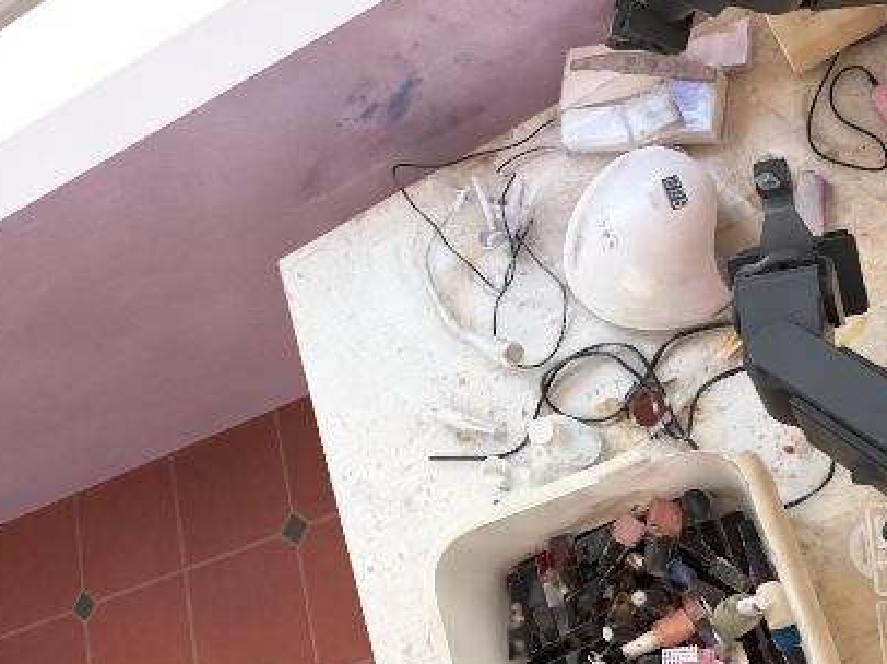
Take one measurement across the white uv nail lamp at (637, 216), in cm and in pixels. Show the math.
True span ~ 18.9 cm
Edge pixels: (628, 152), (656, 334)
Span in the image = sqrt((656 - 628)**2 + (334 - 152)**2) = 184 px
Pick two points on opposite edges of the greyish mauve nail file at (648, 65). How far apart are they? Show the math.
True span ~ 16.5 cm
Edge pixels: (575, 59), (718, 71)
Span in the image = sqrt((718 - 575)**2 + (71 - 59)**2) = 144 px
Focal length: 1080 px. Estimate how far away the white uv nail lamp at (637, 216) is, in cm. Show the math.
Distance = focal length * true span / span in the image = 1080 * 18.9 / 184 = 110.9 cm
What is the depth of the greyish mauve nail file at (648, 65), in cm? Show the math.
Distance = focal length * true span / span in the image = 1080 * 16.5 / 144 = 123.8 cm
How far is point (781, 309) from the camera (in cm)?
78.4
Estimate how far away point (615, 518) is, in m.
1.071
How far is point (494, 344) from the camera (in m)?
1.168
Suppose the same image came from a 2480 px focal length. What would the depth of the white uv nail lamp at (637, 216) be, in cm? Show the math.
Distance = focal length * true span / span in the image = 2480 * 18.9 / 184 = 254.7 cm
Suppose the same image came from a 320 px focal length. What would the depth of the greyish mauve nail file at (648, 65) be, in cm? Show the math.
Distance = focal length * true span / span in the image = 320 * 16.5 / 144 = 36.7 cm
